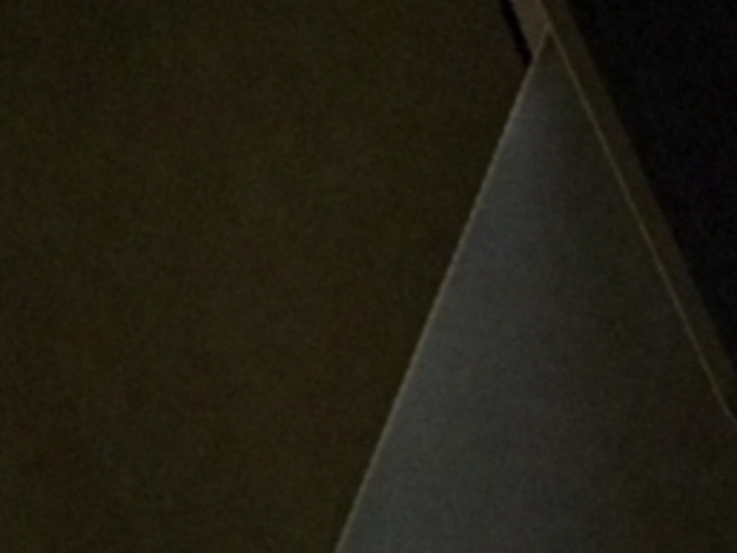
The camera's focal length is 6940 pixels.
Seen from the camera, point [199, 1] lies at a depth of 1.33 meters.
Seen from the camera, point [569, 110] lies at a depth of 1.06 meters.
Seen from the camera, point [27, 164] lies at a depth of 1.44 meters.
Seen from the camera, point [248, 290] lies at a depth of 1.33 meters.
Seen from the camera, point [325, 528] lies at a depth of 1.30 meters.
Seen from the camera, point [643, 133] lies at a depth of 0.98 meters.
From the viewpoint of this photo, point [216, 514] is 1.36 meters away.
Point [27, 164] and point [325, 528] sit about 0.17 meters from each other.
